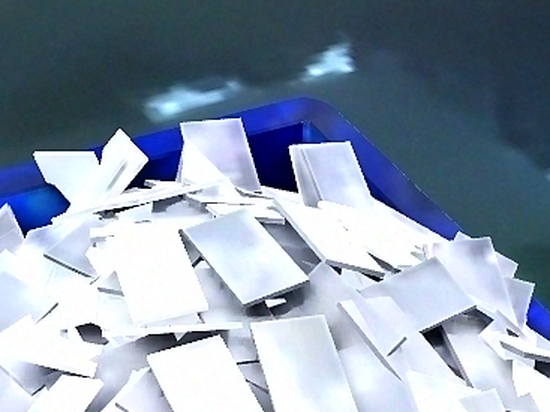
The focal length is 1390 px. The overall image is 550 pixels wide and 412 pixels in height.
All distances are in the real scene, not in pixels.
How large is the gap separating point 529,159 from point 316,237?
28.3 centimetres

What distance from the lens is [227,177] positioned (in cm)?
43.6

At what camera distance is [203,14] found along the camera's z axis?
0.745 metres

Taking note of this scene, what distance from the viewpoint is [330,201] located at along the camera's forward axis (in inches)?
17.01

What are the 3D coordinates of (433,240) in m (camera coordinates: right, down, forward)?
(0.051, 0.011, 0.450)

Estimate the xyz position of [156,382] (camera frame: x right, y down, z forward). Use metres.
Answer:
(-0.030, 0.045, 0.354)

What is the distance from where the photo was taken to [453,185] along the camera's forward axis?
25.03 inches

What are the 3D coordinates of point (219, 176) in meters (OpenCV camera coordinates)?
(-0.018, -0.010, 0.444)

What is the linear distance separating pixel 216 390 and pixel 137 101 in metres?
0.343

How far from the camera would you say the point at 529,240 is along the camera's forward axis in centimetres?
60.7

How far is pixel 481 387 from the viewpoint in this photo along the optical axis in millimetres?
371

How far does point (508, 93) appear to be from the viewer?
27.60 inches

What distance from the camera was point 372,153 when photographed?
493 mm

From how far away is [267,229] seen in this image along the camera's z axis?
0.409m
